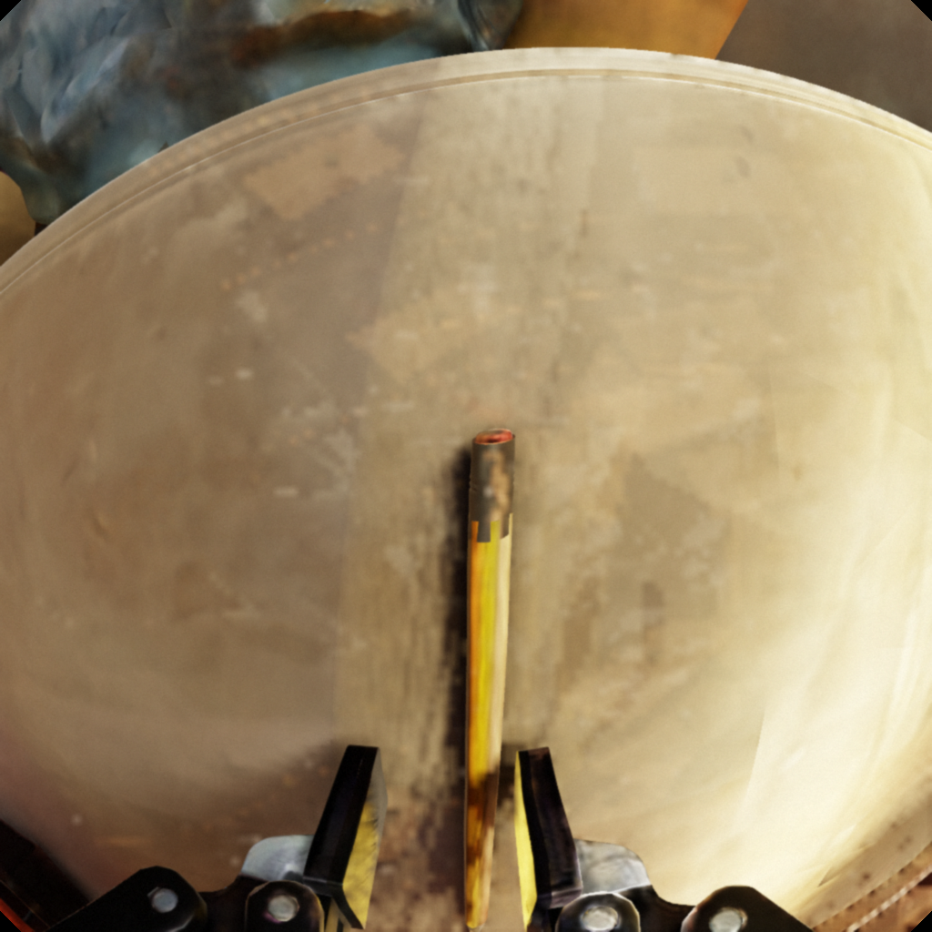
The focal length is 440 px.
Work out whether, in its camera frame, the gripper shifts up or down to point straight at the surface at (322, 504).

up

Determine whether the surface at (625, 177) is within 30 centimetres of the end-effector fingertips. Write 1 for yes and 0 for no.

1

Move the end effector until it points at the surface at (586, 578) — how far in each direction, sideways and vertical? (Unit: centimeters) Leave out the unit. Positive means right and up.

(+2.7, +4.8)

Is the surface at (322, 504) on the gripper's right or left side?

left

